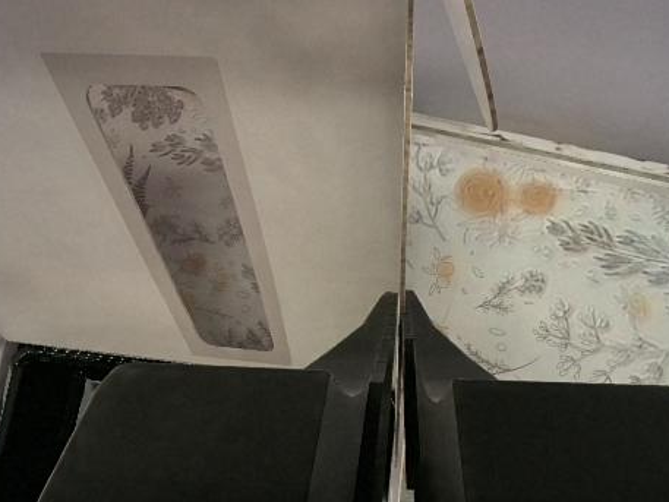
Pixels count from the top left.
the spot at pixel 400,460 camera range - 23 cm
the spot at pixel 535,169 camera depth - 31 cm
the spot at pixel 587,290 distance to camera - 28 cm
